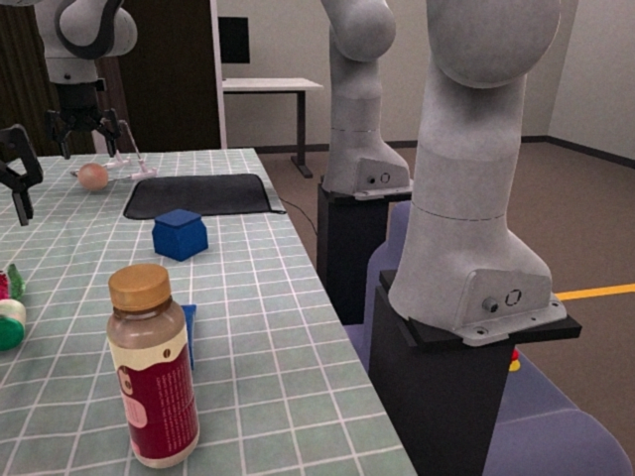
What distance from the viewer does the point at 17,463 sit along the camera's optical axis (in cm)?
35.9

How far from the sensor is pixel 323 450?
38.0 centimetres

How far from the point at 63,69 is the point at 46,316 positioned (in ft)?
1.820

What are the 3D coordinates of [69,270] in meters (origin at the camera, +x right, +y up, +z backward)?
(-0.375, -0.049, -0.660)

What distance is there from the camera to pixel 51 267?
26.38 inches

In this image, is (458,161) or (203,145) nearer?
(458,161)

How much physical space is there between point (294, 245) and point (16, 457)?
477mm

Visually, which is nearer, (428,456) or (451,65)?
(451,65)

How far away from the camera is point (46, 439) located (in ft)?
1.257

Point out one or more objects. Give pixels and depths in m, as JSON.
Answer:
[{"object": "ball", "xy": [97, 180], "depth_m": 0.975}, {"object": "wire rack", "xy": [133, 176], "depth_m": 1.075}, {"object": "blue toy block", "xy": [168, 230], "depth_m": 0.683}, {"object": "coffee bottle", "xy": [158, 440], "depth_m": 0.343}]

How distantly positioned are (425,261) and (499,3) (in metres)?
0.277

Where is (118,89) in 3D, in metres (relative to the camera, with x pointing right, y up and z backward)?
(-0.745, 0.555, -1.631)

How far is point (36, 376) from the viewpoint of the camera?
0.451 m

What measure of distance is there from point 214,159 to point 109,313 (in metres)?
0.792

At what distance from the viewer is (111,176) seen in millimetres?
1105

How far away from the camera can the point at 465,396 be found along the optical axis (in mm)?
566

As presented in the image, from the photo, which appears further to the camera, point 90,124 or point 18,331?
point 90,124

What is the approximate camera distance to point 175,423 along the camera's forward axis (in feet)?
1.129
